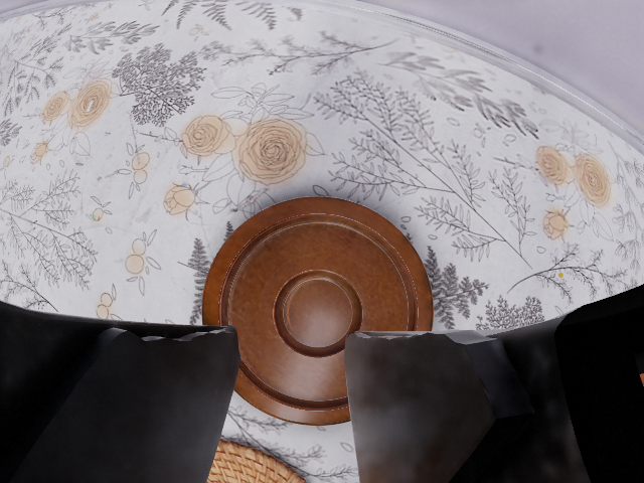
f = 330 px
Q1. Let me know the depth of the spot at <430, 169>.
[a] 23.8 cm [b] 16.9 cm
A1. [b] 16.9 cm

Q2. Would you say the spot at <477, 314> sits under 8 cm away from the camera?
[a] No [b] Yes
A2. [a] No

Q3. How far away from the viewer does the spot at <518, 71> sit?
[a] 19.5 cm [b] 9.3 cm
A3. [a] 19.5 cm

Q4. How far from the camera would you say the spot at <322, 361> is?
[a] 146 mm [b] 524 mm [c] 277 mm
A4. [a] 146 mm

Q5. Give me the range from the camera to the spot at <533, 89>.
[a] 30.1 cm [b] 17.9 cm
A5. [b] 17.9 cm

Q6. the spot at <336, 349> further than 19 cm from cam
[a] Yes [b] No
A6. [b] No

